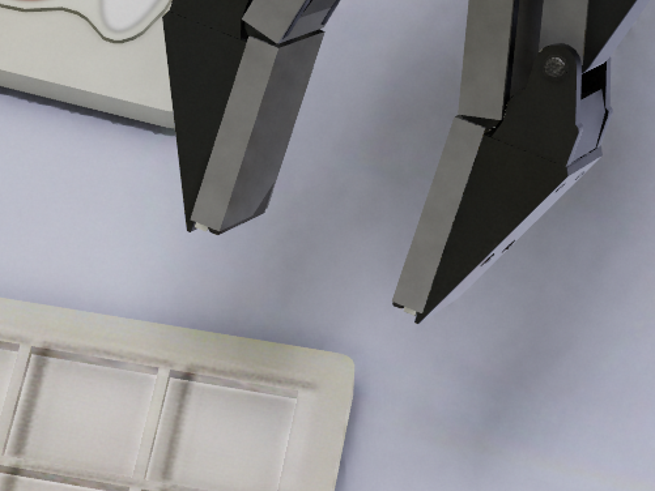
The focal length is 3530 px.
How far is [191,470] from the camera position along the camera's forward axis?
688 millimetres

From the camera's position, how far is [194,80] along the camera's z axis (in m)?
0.642

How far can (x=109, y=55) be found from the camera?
2.453ft

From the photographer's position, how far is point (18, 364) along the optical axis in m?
0.699

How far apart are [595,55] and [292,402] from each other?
0.370 ft

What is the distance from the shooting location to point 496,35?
2.043 ft

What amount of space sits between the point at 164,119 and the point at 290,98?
90 mm

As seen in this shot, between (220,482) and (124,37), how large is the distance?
113 mm

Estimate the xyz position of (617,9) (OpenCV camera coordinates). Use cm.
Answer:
(5.1, -4.1, 62.1)

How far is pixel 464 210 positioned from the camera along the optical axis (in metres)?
0.630

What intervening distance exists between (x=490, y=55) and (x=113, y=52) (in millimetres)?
145

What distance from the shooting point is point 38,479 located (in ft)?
2.249

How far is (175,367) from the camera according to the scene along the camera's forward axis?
699 millimetres

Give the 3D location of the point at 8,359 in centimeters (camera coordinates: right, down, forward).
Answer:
(-6.3, 2.3, 70.3)

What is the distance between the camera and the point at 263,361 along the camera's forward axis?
0.701 metres

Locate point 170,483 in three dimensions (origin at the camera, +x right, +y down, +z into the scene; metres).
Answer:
(-0.030, 0.046, 0.686)
